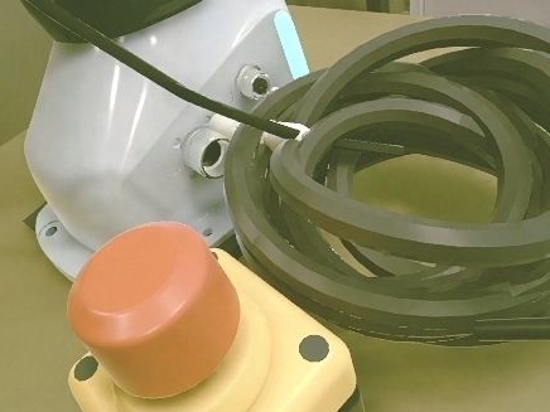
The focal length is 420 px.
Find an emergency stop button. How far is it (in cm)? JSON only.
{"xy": [140, 318], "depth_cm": 9.2}
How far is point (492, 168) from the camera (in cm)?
18.6
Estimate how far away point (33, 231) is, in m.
0.303
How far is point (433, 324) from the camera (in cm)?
13.2
